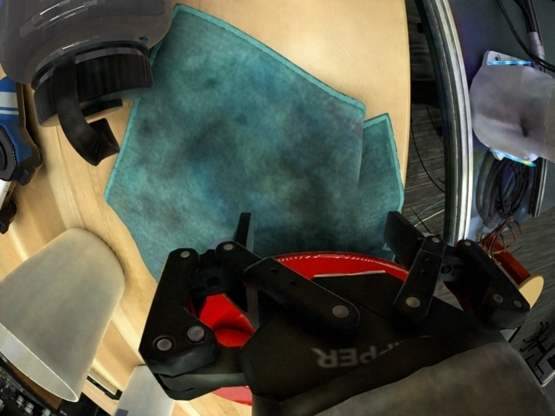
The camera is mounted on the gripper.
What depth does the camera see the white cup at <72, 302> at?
12.0 cm
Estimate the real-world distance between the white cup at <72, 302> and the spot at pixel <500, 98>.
49.6 cm
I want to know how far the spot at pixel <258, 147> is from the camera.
14.9 cm
